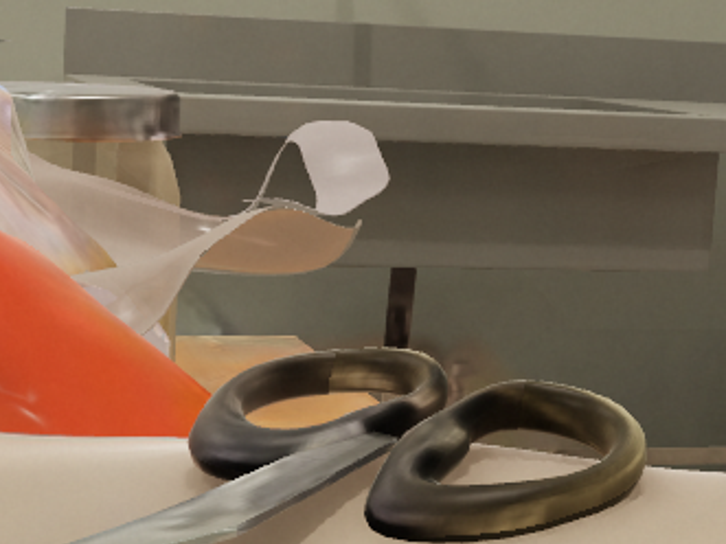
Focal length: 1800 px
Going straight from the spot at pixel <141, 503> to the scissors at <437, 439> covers four centimetres.
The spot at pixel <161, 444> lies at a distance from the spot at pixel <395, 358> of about five centimetres.
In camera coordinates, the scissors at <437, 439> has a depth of twenty-six centimetres.
